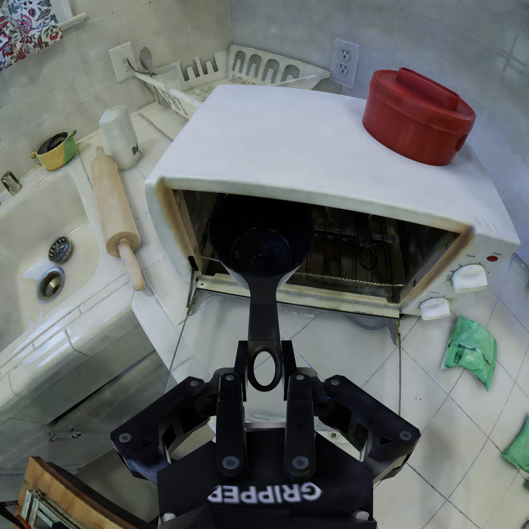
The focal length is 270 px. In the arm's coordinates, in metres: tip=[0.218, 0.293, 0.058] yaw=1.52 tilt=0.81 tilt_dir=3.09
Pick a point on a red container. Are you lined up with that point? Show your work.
Red container: pixel (429, 138)
Spot straight below the gripper: (264, 378)
Offset right in the picture ≈ 0.154 m
Offset up in the picture ≈ 0.164 m
Picture right, in the arm's axes = (cos(yaw), sin(yaw)) = (cos(1.52), sin(1.52)) = (0.051, 0.999)
Picture up, in the arm's axes = (-sin(yaw), cos(yaw)) = (-0.999, 0.051)
Move = offset right · picture right + offset up · picture up = 0.154 · (0.051, 0.999) + 0.164 · (-0.999, 0.051) = (-0.156, 0.162) m
New position = tip + move = (0.218, 0.293) + (-0.156, 0.162) = (0.062, 0.455) m
Distance to move = √((-0.156)² + 0.162²) = 0.225 m
Lined up (within 0.02 m)? 0.225 ≥ 0.02, so no
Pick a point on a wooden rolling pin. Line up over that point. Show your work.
Wooden rolling pin: pixel (123, 237)
Spot straight below the gripper: (264, 378)
Offset right in the picture ≈ -0.216 m
Offset up in the picture ≈ 0.192 m
Picture right, in the arm's axes = (cos(yaw), sin(yaw)) = (cos(1.52), sin(1.52)) = (0.051, 0.999)
Picture up, in the arm's axes = (-sin(yaw), cos(yaw)) = (-0.999, 0.051)
Move = offset right · picture right + offset up · picture up = -0.216 · (0.051, 0.999) + 0.192 · (-0.999, 0.051) = (-0.203, -0.206) m
New position = tip + move = (0.218, 0.293) + (-0.203, -0.206) = (0.015, 0.087) m
Distance to move = √((-0.203)² + (-0.206)²) = 0.289 m
Lined up already (within 0.02 m)? 0.289 ≥ 0.02, so no
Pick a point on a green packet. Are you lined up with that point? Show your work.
Green packet: pixel (476, 344)
Spot straight below the gripper: (264, 378)
Offset right in the picture ≈ 0.311 m
Offset up in the picture ≈ 0.018 m
Picture right, in the arm's axes = (cos(yaw), sin(yaw)) = (cos(1.52), sin(1.52)) = (0.051, 0.999)
Picture up, in the arm's axes = (-sin(yaw), cos(yaw)) = (-0.999, 0.051)
Move = offset right · picture right + offset up · picture up = 0.311 · (0.051, 0.999) + 0.018 · (-0.999, 0.051) = (-0.002, 0.312) m
New position = tip + move = (0.218, 0.293) + (-0.002, 0.312) = (0.216, 0.605) m
Distance to move = √((-0.002)² + 0.312²) = 0.312 m
Lined up (within 0.02 m)? 0.312 ≥ 0.02, so no
